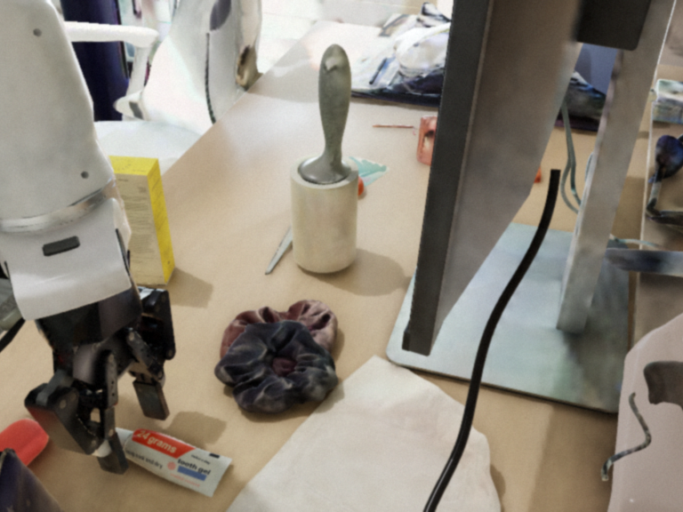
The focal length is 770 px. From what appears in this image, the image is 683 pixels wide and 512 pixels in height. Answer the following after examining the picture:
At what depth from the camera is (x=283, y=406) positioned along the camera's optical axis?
2.079 feet

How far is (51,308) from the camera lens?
0.42m

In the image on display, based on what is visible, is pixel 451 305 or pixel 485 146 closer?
pixel 485 146

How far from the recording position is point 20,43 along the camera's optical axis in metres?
0.40

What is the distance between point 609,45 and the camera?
1.812 feet

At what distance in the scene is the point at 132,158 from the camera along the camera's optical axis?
717 mm

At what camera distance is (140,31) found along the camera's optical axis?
5.121 ft

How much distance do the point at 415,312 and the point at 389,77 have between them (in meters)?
0.71

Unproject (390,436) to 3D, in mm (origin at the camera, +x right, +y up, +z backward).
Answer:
(40, -146, -623)

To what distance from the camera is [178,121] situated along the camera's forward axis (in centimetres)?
160.5

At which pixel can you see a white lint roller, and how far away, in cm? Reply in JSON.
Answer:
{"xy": [335, 178], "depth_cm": 72.9}

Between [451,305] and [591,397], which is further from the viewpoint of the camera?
[591,397]

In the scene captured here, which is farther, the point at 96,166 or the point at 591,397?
the point at 591,397

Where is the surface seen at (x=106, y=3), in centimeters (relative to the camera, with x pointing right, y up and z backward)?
(-60.7, 65.4, -195.3)

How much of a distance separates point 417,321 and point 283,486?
0.681 ft

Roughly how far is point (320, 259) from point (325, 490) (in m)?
0.26

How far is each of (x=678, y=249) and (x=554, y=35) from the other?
1.510ft

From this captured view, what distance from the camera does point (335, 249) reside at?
76.5 cm
